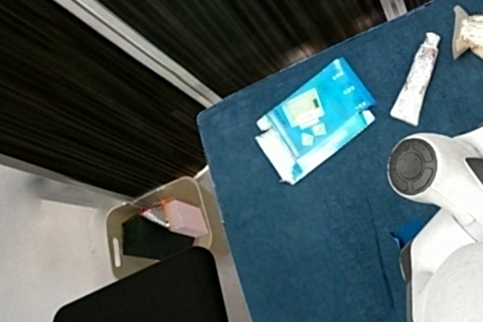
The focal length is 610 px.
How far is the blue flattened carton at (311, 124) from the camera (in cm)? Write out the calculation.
True size ≈ 23.9 cm
Edges: (268, 157), (363, 86)
Size in the image = √((363 - 268)² + (157 - 86)²) = 119 px
Depth = focal length · true size / size in the image = 610 · 23.9 / 119 = 122.5 cm
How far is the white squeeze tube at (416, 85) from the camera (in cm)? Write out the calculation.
True size ≈ 15.9 cm
Edges: (403, 120), (433, 45)
Size in the image = √((433 - 403)² + (120 - 45)²) = 81 px
Depth = focal length · true size / size in the image = 610 · 15.9 / 81 = 119.7 cm
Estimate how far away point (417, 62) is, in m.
1.201
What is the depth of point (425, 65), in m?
1.191
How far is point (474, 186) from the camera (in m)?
0.702
